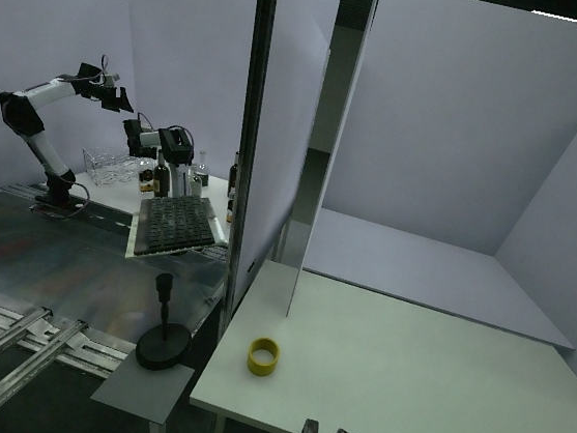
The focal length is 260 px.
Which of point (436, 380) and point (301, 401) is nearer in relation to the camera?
point (301, 401)

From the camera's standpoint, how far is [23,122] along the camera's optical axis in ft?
3.175

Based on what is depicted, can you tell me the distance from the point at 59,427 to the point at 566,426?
6.031 feet

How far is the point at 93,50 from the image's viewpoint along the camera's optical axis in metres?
1.453

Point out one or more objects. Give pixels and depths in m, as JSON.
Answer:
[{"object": "black round-based stand", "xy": [165, 337], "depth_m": 0.702}, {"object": "black slotted panel", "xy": [180, 219], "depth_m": 0.604}]

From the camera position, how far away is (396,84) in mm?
1376

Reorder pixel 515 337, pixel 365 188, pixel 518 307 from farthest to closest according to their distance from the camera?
pixel 365 188 > pixel 518 307 > pixel 515 337

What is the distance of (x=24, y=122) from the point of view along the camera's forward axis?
0.969 m

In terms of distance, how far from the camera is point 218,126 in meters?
1.733

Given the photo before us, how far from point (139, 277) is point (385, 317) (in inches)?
35.89

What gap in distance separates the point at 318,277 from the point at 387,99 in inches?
41.82

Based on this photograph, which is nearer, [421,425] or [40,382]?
[421,425]

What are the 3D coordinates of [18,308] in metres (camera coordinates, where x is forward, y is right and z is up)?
(0.752, -0.737, -0.251)

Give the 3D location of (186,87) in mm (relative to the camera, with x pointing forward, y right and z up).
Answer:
(1677, -643, 826)

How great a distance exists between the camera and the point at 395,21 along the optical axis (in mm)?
1267

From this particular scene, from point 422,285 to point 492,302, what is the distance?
1.148ft

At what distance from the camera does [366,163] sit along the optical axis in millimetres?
1585

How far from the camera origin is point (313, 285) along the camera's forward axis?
3.477 feet
